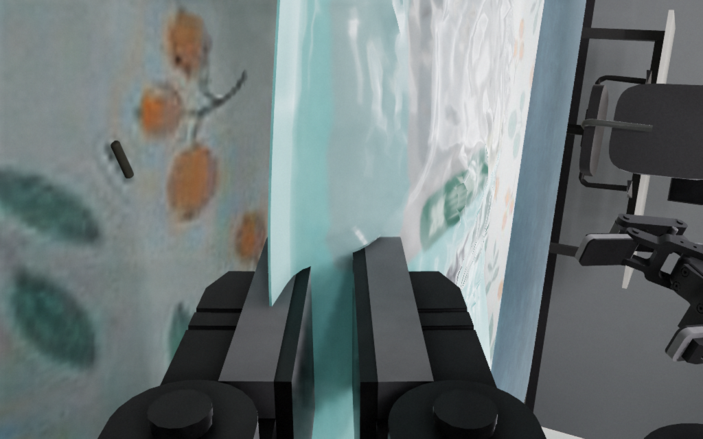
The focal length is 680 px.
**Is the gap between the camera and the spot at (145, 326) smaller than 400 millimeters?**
Yes.

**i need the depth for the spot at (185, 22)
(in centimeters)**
Around 23.0 centimeters.

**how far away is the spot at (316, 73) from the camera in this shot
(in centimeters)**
Around 7.6 centimeters.

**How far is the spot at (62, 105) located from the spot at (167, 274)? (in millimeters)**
Around 75 millimeters.

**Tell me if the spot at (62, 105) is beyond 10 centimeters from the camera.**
Yes.

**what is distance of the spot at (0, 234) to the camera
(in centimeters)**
Around 17.9 centimeters.

